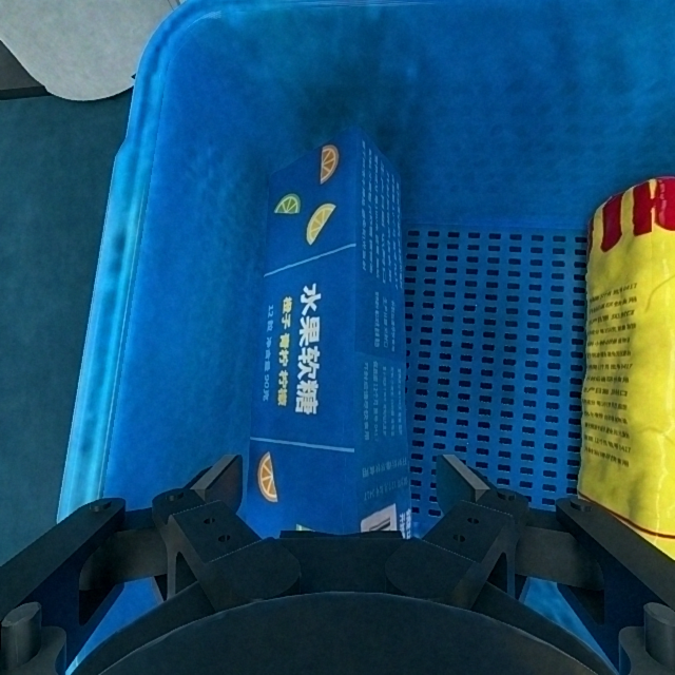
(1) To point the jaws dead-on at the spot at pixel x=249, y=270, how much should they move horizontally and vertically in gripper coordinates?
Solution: 1.8 in to the left and 3.8 in up.
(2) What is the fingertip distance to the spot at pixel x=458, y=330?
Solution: Approx. 4.2 in.
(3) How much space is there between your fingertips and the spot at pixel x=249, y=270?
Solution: Approx. 4.3 in.
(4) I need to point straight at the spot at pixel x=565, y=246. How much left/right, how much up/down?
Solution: 5.2 in to the right and 4.6 in up.
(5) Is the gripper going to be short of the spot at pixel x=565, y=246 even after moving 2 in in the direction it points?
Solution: No.
